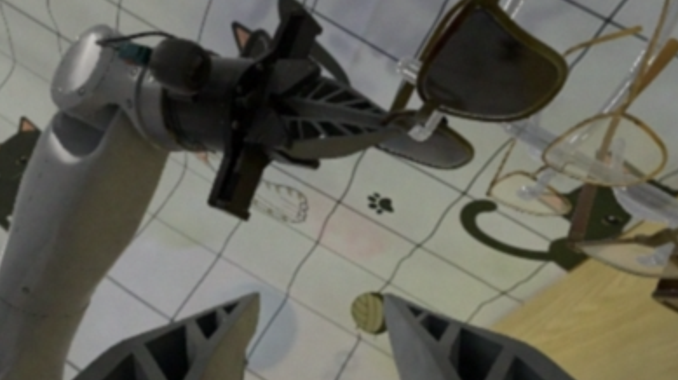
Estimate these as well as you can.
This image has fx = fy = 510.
The thin gold wire frame glasses @ (614, 156): how do the jaws need to move on all three axes to get there? Tell me briefly.
11.5 centimetres to the right, 1.5 centimetres up and 9.8 centimetres forward.
how much do we shift the wrist sideways to center the fingers on the point at (81, 288)
Tell me briefly.
About 20.3 centimetres to the left, I think.
Give me the in-plane correction for aiming the gripper at the olive brown sunglasses @ (488, 67). Answer in a sentence.
Move the gripper 6.5 centimetres to the right and 4.9 centimetres up.
Please report the distance between the fingertips and the point at (664, 285). Tell me briefly.
About 27.5 centimetres from the point at (664, 285).
